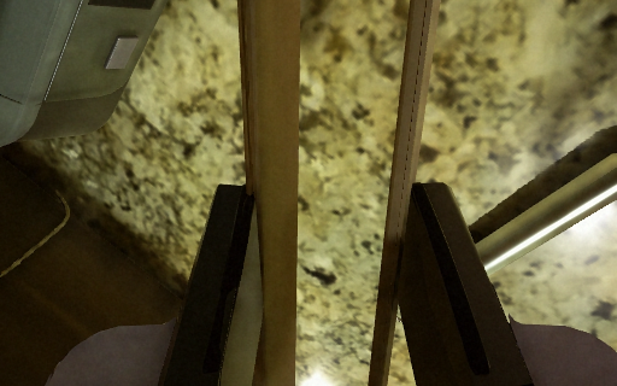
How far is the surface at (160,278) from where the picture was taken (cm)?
35.7

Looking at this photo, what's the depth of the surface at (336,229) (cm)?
28.6

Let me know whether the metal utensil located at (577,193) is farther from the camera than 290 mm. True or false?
False

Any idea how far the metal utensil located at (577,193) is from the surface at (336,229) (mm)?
129

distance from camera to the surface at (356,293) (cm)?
30.5

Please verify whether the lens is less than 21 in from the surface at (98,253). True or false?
True

